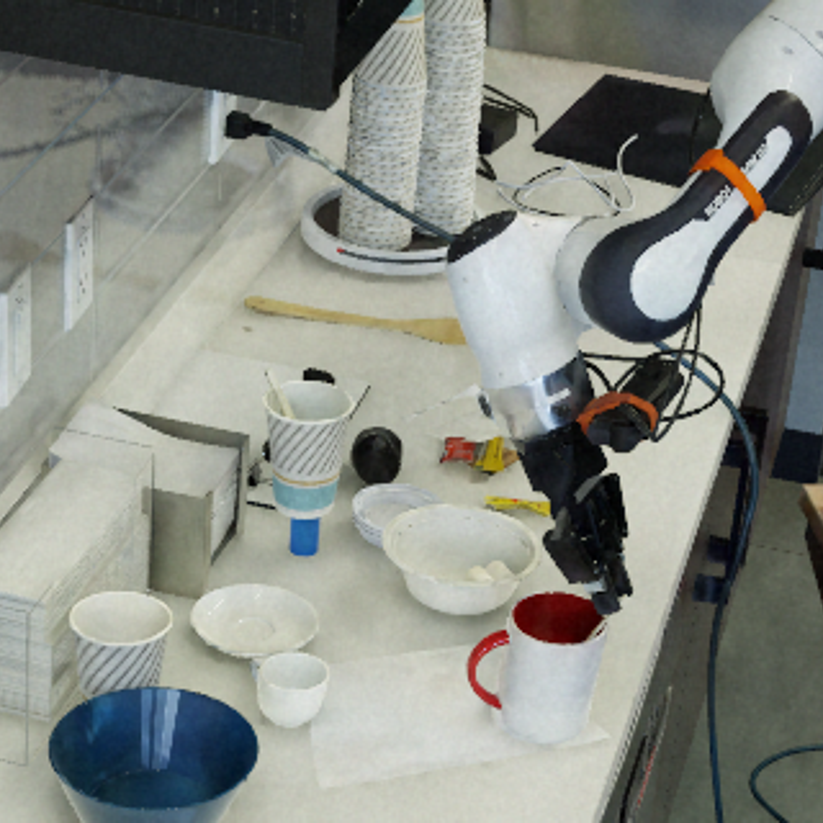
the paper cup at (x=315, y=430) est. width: 0.2 feet.
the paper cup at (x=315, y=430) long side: 0.4 feet.
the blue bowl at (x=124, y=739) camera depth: 7.6 feet.
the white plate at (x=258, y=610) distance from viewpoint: 8.3 feet.
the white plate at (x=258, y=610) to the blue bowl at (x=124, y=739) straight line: 0.9 feet.
